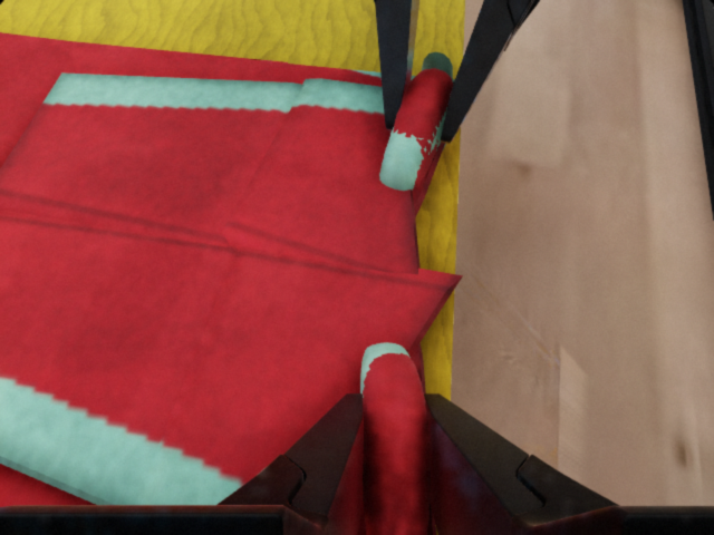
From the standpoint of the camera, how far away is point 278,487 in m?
0.07

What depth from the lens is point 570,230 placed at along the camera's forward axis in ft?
0.89

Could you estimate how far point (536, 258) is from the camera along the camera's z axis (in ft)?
0.86

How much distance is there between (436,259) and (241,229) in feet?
0.19

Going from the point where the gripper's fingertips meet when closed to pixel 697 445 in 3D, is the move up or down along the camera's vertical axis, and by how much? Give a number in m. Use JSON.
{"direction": "down", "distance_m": 0.037}

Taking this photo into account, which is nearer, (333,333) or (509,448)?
(509,448)

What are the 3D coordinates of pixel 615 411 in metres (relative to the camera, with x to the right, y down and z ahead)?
(0.105, 0.059, 0.221)

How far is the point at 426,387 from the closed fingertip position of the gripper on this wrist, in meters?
0.02

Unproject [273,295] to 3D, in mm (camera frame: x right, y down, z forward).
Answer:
(-21, 7, 137)

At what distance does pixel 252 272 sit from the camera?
0.461ft

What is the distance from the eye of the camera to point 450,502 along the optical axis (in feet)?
0.30

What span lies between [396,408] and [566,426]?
14.2 cm

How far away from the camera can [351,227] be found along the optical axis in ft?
0.49

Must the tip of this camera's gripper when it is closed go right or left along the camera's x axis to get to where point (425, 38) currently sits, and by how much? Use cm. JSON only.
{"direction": "right", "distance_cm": 2.0}

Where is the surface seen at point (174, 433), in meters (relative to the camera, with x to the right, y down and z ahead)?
(-0.039, 0.036, 0.117)

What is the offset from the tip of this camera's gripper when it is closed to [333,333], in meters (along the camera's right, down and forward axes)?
(-0.013, -0.017, 0.014)

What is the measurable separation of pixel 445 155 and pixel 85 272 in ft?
0.38

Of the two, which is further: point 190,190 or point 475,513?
point 190,190

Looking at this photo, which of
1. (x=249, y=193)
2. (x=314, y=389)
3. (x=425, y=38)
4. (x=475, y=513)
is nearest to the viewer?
(x=475, y=513)

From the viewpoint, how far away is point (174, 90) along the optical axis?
0.584ft

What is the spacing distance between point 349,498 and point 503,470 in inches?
0.97

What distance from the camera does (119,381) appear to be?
0.12 m

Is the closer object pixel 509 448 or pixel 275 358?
pixel 509 448

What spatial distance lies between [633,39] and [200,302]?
13.94 inches

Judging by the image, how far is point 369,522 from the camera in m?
0.10

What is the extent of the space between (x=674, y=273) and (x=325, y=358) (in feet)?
0.68

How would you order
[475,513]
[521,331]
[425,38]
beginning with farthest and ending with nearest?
1. [521,331]
2. [425,38]
3. [475,513]
